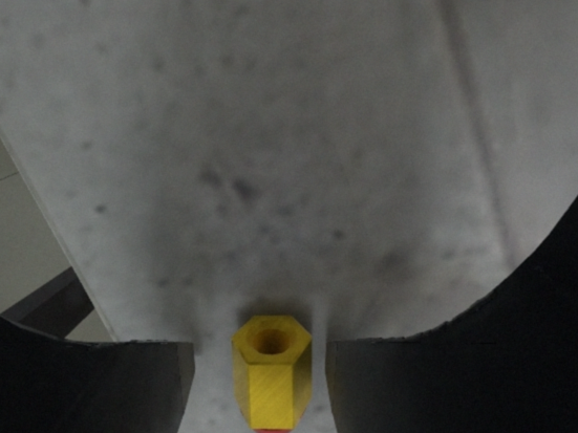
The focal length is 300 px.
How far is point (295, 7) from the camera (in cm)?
8.5
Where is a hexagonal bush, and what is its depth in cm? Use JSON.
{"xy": [283, 366], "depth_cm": 8.2}
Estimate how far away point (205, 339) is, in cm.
10.5
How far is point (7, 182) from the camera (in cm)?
92.6
